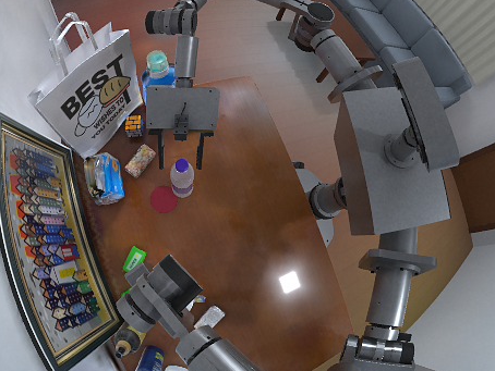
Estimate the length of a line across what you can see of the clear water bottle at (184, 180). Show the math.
True size ≈ 5.7 cm
Edge pixels: (171, 180), (194, 180)
Apparent size = 194 - 171 = 23 px
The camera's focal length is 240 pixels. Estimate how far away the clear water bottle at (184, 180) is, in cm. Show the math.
Distance = focal length * true size / apparent size = 240 * 5.7 / 23 = 59.5 cm
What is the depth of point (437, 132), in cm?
20.8
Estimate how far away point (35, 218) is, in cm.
43.4
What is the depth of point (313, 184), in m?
1.369
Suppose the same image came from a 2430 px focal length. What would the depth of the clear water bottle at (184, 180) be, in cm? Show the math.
Distance = focal length * true size / apparent size = 2430 * 5.7 / 23 = 602.2 cm
